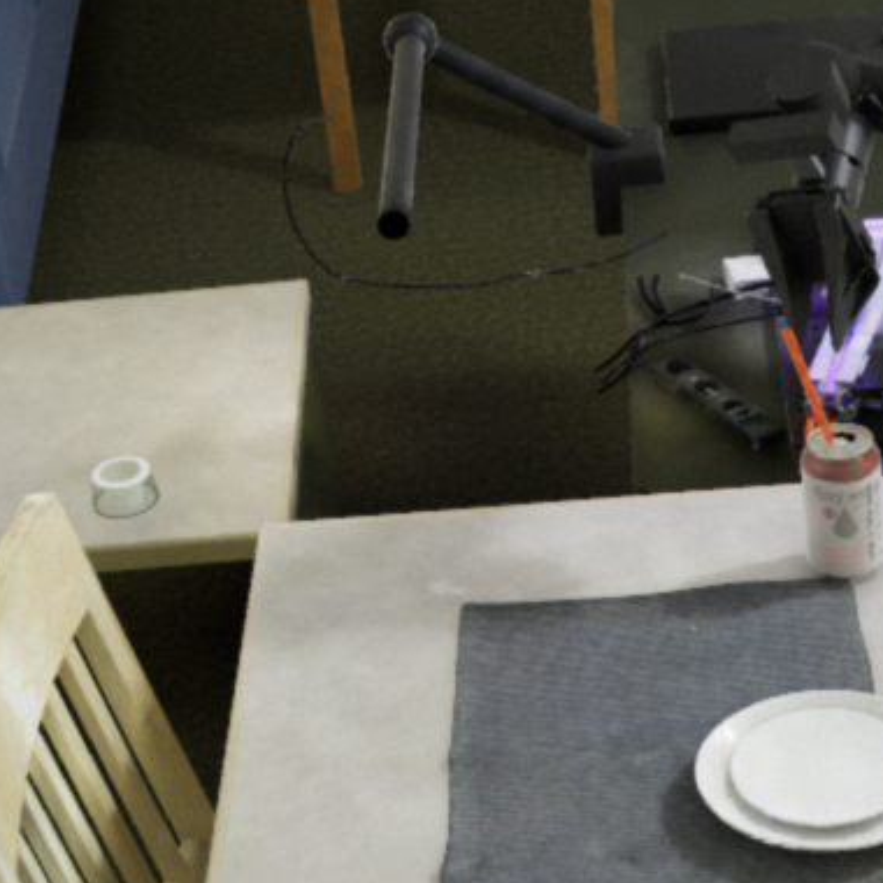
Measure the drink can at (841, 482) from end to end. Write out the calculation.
True size ≈ 13.0 cm
Opposite edges: (839, 423), (846, 578)
Size in pixels = sqrt((846 - 839)^2 + (578 - 423)^2) = 155 px
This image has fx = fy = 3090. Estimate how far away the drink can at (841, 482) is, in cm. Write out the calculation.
Depth = focal length * true size / size in pixels = 3090 * 13.0 / 155 = 259.2 cm
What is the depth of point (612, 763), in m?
2.398
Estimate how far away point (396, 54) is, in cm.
311.8
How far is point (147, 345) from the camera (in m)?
3.853
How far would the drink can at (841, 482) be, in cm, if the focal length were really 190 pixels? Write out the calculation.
Depth = focal length * true size / size in pixels = 190 * 13.0 / 155 = 15.9 cm
